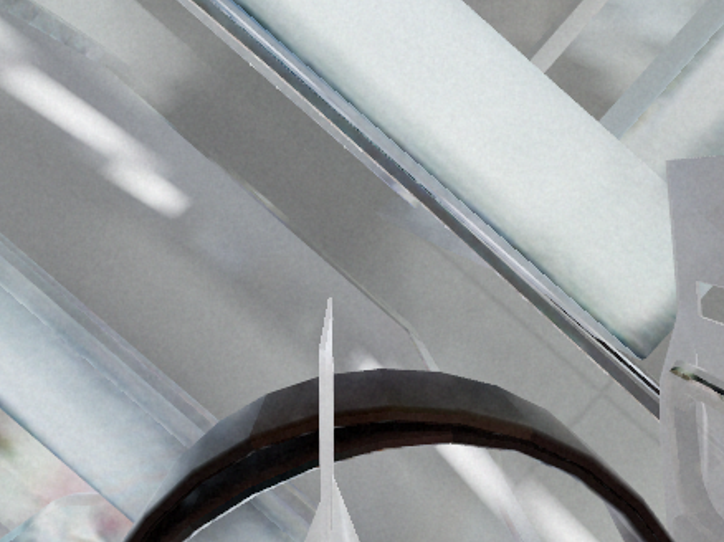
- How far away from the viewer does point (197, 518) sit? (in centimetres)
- Estimated at 13.9 cm.
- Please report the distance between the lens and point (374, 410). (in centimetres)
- Its depth is about 13.8 cm.
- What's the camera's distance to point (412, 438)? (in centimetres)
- That's 13.8 cm.
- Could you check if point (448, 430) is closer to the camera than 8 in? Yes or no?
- Yes
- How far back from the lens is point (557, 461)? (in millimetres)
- Around 139 mm.
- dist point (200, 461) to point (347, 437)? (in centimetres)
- The distance is about 3.0 cm.
